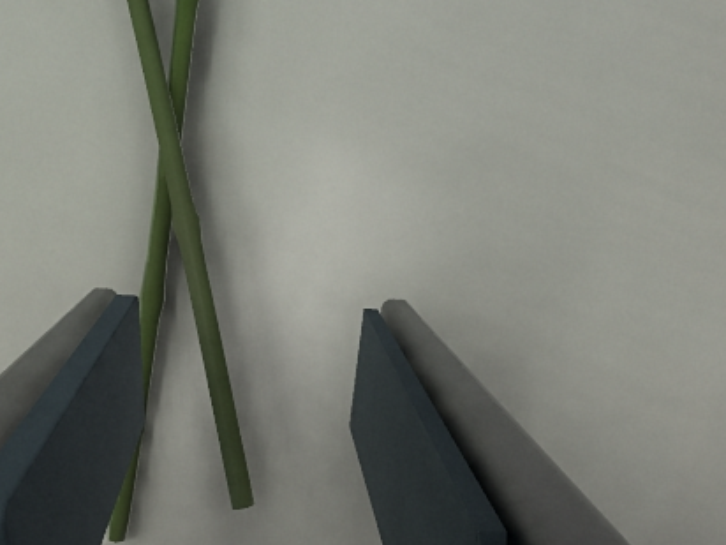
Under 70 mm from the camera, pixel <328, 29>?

no

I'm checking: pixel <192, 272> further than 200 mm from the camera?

no

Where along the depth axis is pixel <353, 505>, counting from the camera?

The camera is 122 mm from pixel <353, 505>.

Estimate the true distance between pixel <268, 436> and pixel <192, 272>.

Roughly 45 mm.

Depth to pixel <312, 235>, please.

Depth: 129 mm.

